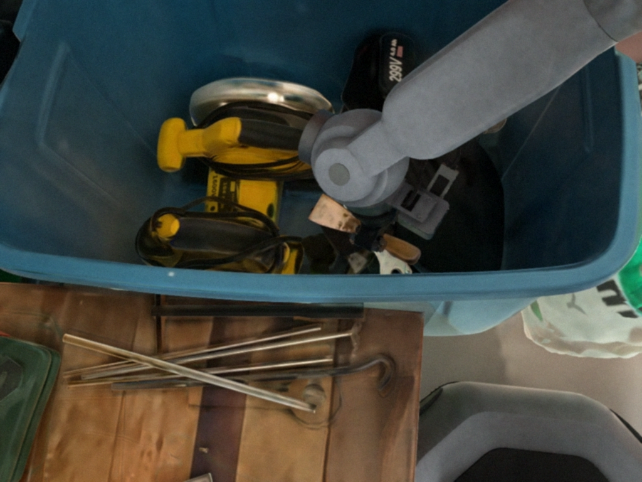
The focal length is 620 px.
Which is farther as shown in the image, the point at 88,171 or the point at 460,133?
the point at 88,171

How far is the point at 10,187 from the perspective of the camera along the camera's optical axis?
67.0 cm

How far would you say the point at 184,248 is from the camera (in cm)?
81.2

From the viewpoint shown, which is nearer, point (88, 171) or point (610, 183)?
point (610, 183)

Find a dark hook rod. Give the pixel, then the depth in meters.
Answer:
(241, 379), 0.659 meters

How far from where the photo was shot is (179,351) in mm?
675

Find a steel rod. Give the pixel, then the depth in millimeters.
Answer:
[142,358], 667 millimeters

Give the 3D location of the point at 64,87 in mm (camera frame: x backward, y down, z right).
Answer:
(-758, -188, -315)

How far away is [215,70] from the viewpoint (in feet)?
3.40

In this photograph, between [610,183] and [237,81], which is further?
[237,81]

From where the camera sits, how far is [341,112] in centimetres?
97.0

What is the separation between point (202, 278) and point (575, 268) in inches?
13.27

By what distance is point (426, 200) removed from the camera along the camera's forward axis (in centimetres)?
64.7

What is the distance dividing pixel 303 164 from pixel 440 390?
0.58 m

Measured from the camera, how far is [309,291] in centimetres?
56.0

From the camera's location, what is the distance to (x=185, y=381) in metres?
0.66

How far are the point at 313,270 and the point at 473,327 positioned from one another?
25.9 centimetres

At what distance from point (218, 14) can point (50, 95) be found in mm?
300

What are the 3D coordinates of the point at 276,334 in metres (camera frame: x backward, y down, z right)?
(-0.671, 0.102, -0.049)
